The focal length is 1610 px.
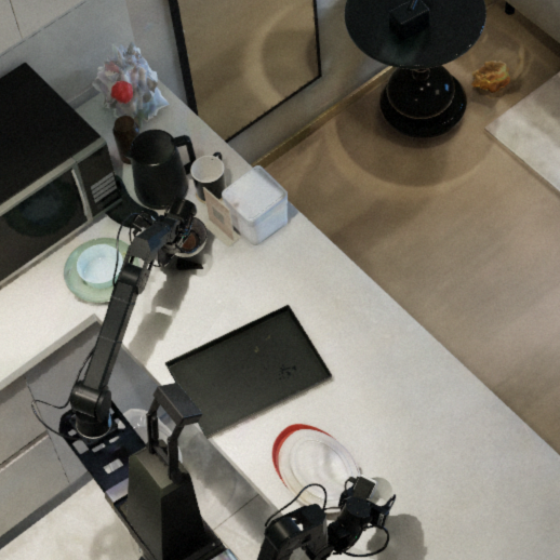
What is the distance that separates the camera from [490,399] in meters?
3.953

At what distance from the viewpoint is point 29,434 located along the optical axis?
14.408 feet

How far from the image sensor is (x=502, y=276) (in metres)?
5.141

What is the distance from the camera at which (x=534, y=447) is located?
387.4 cm

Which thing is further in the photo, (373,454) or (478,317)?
(478,317)

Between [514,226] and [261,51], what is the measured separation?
101.3 centimetres

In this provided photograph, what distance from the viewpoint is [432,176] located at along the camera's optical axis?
17.622ft

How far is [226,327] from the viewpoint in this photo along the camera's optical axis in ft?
13.524

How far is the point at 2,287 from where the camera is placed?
13.906ft

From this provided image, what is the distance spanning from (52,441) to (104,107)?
949 millimetres

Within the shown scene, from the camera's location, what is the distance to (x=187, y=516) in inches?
142.27

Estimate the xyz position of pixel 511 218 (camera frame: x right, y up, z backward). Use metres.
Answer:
(0.760, 0.200, -5.258)

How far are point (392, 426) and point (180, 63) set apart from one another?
141.8 centimetres

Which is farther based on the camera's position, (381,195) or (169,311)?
(381,195)

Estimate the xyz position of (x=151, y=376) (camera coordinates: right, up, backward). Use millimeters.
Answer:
(-325, -246, -4077)

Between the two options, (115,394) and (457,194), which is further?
(457,194)

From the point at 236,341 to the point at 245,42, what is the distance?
119.1 centimetres
